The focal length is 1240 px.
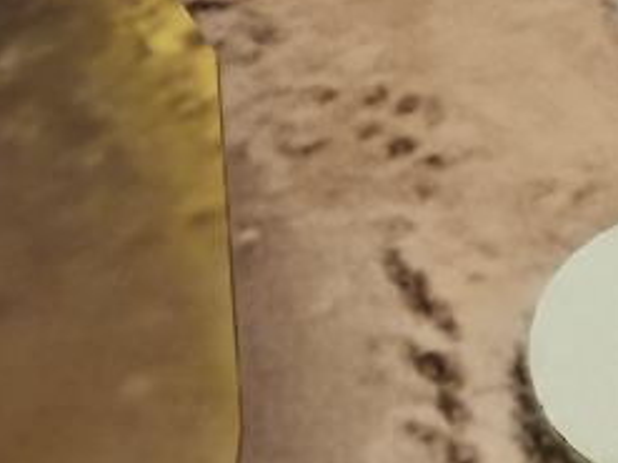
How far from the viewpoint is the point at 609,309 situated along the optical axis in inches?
5.36

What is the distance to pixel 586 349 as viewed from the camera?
13.4cm

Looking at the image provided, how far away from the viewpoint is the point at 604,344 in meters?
0.134

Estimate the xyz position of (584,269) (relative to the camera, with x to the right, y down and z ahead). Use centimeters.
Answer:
(3.1, 0.4, 14.0)

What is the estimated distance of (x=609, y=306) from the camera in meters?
0.136

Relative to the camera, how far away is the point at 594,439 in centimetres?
12.8

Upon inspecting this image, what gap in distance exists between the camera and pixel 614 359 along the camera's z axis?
0.435 ft

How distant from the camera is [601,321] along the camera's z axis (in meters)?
0.136

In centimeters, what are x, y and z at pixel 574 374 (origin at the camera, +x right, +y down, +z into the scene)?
(2.9, 1.6, 13.3)

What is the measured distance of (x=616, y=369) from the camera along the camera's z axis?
132 millimetres

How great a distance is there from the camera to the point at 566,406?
5.16 inches

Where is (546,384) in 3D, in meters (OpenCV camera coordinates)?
(0.026, 0.017, 0.133)
